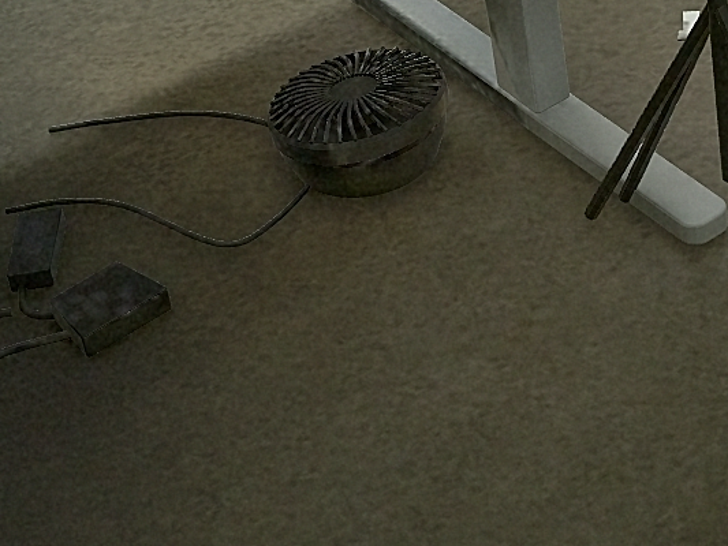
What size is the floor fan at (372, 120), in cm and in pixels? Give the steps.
Actual size ≈ 20.0 cm
Edge pixels: (276, 147), (449, 99)
Size in the image = sqrt((449 - 276)^2 + (147 - 99)^2) = 180 px
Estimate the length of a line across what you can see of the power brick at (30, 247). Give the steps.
Actual size ≈ 5.4 cm
Edge pixels: (12, 244), (59, 254)
Size in the image = sqrt((59 - 12)^2 + (254 - 244)^2) = 48 px
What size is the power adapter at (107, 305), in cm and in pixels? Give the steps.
Actual size ≈ 10.6 cm
Edge pixels: (66, 330), (152, 279)
Size in the image = sqrt((152 - 66)^2 + (330 - 279)^2) = 100 px
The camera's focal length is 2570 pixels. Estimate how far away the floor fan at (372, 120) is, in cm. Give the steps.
Depth = focal length * actual size / size in the image = 2570 * 20.0 / 180 = 285.6 cm
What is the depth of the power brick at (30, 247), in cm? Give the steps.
Depth = focal length * actual size / size in the image = 2570 * 5.4 / 48 = 289.1 cm
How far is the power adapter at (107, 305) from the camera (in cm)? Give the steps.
Depth = focal length * actual size / size in the image = 2570 * 10.6 / 100 = 272.4 cm
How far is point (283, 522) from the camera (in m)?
2.50
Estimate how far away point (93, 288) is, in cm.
276.9
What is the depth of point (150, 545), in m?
2.50
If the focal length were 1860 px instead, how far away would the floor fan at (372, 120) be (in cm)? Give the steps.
Depth = focal length * actual size / size in the image = 1860 * 20.0 / 180 = 206.7 cm
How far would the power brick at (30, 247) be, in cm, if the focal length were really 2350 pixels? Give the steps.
Depth = focal length * actual size / size in the image = 2350 * 5.4 / 48 = 264.4 cm
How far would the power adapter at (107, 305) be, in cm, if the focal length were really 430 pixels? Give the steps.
Depth = focal length * actual size / size in the image = 430 * 10.6 / 100 = 45.6 cm
